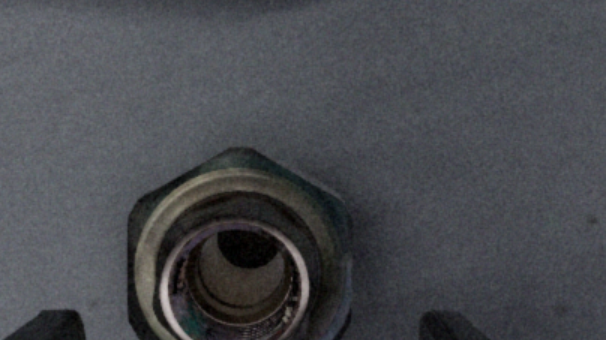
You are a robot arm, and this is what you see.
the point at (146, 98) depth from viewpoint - 20.0 cm.
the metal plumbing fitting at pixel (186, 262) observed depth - 16.4 cm.
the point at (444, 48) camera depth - 20.0 cm.
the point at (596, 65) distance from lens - 20.1 cm.
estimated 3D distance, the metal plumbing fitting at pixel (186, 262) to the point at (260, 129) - 4.6 cm.
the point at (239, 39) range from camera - 20.0 cm.
